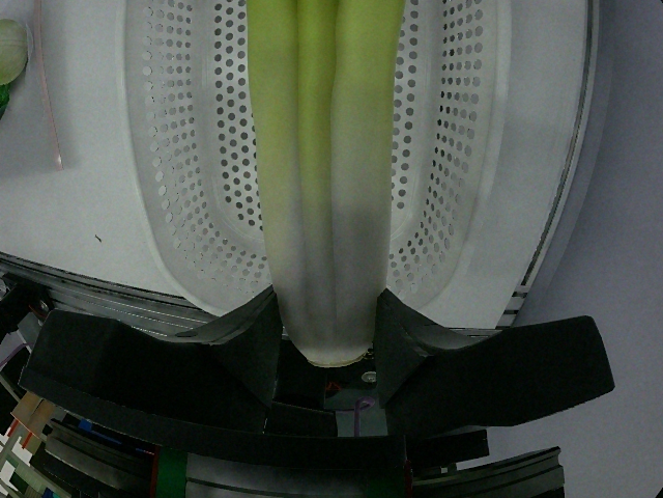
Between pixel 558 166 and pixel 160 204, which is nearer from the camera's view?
pixel 160 204

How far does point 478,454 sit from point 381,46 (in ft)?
0.409

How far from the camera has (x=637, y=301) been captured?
0.557ft

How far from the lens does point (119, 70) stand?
135mm

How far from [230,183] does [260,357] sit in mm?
201

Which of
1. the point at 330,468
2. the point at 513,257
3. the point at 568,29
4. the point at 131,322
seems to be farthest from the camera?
the point at 131,322

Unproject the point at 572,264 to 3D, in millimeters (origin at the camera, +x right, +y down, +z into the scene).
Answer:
(291, 18, 278)

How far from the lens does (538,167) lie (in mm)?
234

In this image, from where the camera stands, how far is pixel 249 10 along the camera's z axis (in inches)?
3.13

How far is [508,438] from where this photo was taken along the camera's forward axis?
1.088ft

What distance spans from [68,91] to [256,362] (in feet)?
1.218

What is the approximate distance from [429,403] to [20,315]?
70.3 centimetres

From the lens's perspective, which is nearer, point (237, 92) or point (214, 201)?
point (237, 92)

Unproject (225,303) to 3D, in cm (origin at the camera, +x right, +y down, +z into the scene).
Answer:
(-8.9, 4.5, 23.6)

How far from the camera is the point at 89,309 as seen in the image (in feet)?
1.270

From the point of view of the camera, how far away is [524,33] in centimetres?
17.3

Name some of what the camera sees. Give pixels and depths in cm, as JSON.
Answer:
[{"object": "white plastic basket", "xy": [199, 65], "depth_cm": 20.4}]

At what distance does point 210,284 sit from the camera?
330 mm
